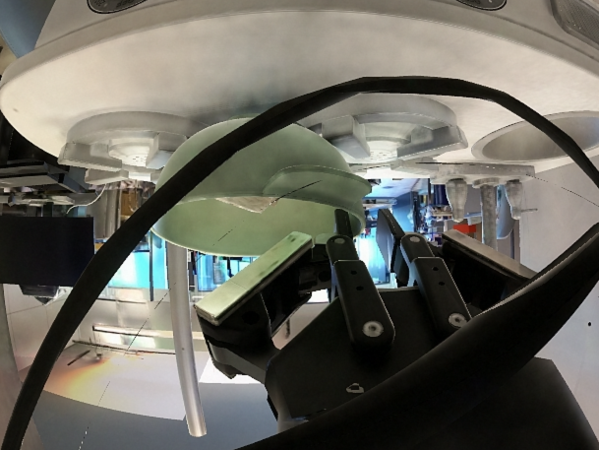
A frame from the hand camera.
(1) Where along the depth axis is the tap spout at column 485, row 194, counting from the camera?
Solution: ~30.4 cm.
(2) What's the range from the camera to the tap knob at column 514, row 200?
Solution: ~30.2 cm.
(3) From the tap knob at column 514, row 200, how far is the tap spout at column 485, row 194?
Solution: ~5.1 cm.
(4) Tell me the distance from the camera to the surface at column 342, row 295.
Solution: ~8.7 cm.
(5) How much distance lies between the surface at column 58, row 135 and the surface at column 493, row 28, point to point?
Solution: ~25.9 cm.
